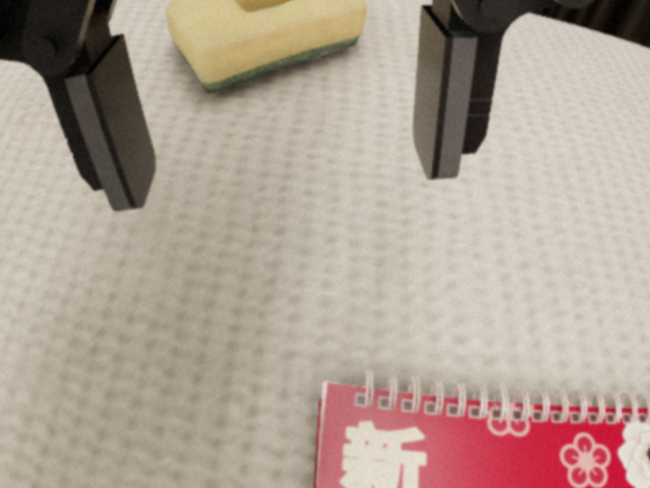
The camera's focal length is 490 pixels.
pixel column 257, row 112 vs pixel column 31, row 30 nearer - Pixel column 31, row 30
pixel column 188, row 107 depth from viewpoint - 0.26 meters
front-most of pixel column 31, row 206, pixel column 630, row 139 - Pixel column 31, row 206
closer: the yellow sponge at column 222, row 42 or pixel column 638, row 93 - The yellow sponge at column 222, row 42
